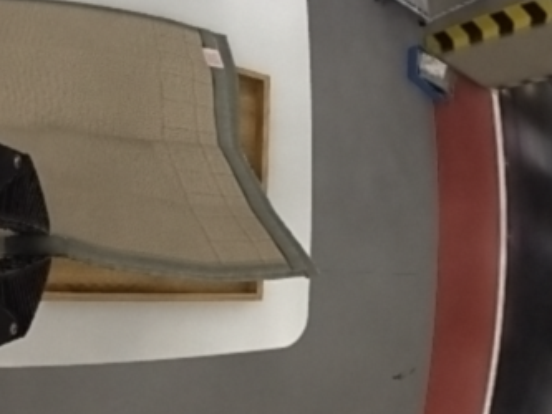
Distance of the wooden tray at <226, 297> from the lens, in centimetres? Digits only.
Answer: 43.1
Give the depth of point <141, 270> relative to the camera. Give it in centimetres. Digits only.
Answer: 23.1
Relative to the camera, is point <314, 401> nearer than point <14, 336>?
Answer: Nope
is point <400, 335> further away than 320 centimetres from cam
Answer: Nope
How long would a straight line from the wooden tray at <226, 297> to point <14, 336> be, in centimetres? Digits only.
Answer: 30.9
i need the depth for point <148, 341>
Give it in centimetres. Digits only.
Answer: 40.2
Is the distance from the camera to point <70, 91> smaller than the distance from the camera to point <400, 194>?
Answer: Yep
